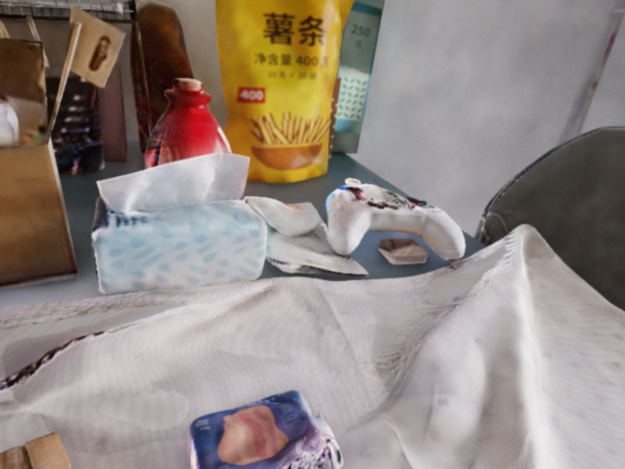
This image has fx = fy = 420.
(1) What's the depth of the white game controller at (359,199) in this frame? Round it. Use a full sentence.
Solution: The distance from the camera to the white game controller at (359,199) comes out to 50 centimetres.
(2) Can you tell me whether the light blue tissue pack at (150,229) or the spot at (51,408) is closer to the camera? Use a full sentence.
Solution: Of the spot at (51,408) and the light blue tissue pack at (150,229), the one nearer the lens is the spot at (51,408).
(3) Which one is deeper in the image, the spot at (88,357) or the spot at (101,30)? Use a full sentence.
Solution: As for the spot at (101,30) and the spot at (88,357), the farther away is the spot at (101,30).
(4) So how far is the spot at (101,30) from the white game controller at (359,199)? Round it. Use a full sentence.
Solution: As the crow flies, the spot at (101,30) to the white game controller at (359,199) is 30 centimetres.
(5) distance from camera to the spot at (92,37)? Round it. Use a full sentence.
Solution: In camera coordinates, the spot at (92,37) has a depth of 35 centimetres.
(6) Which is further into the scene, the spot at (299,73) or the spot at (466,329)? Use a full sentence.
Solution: Comparing the spot at (299,73) with the spot at (466,329), the object at greater depth is the spot at (299,73).
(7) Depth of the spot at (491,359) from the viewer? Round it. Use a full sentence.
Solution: The depth of the spot at (491,359) is 31 centimetres.
